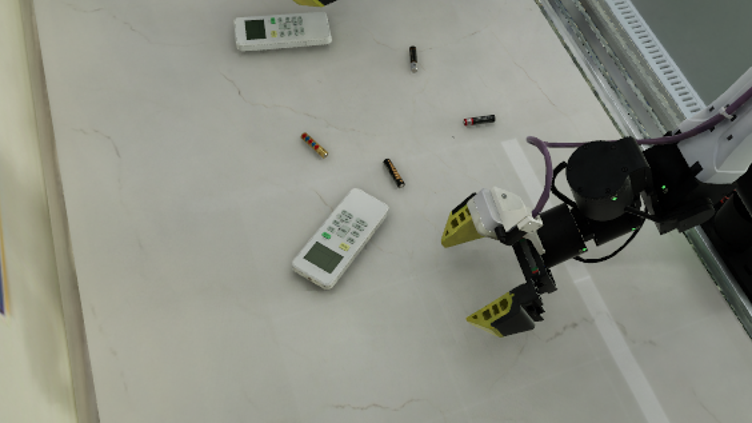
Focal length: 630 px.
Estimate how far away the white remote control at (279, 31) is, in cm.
86.2
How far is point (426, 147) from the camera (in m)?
0.83
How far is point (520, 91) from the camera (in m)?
0.90
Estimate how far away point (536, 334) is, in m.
0.72
